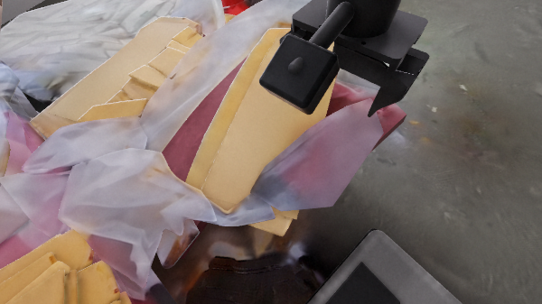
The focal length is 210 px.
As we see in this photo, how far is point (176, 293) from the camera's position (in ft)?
3.516

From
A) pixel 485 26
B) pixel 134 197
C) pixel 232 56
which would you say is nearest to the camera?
pixel 134 197

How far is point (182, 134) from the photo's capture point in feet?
2.642

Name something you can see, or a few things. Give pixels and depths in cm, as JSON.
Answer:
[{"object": "plastic bag", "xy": [209, 13], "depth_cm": 104.4}, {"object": "translucent plastic sheet", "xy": [137, 188], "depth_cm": 63.4}, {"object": "packet", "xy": [152, 76], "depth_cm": 87.1}]

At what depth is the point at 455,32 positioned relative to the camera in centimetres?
129.2

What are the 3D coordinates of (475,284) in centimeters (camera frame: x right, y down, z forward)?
(76.8, 49.1, 76.8)

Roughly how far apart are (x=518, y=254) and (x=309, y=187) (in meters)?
0.939

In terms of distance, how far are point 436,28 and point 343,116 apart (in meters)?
1.522

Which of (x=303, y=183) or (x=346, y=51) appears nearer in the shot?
(x=346, y=51)

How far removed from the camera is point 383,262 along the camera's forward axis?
727 millimetres

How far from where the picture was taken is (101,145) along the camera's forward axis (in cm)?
70.1

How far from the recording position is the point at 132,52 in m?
1.082

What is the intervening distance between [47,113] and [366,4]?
53.49 inches

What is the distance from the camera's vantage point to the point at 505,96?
1.019 metres

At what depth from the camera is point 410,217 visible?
919mm

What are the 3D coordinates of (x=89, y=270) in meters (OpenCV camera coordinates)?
(-0.358, 0.233, 0.483)

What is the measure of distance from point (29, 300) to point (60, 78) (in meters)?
1.476

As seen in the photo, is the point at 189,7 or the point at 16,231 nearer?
the point at 16,231
